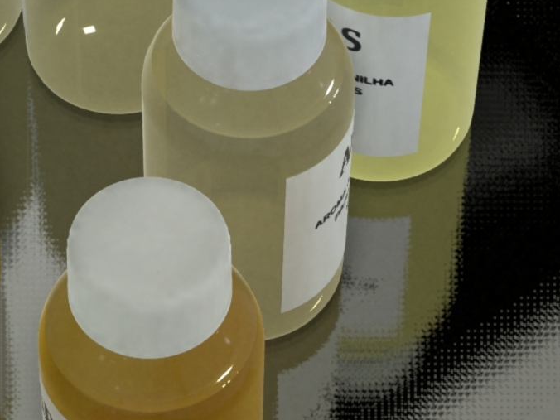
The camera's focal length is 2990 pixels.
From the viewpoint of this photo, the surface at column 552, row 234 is 65.2 cm away.
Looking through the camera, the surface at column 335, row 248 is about 62.3 cm away.
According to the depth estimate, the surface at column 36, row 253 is 64.7 cm from the camera.
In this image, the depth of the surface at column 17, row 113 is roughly 66.8 cm.
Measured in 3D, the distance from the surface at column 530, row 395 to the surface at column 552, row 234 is 4.2 cm.
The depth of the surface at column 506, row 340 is 63.6 cm.
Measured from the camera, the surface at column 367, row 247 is 64.9 cm away.
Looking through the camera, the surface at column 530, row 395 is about 62.8 cm away.
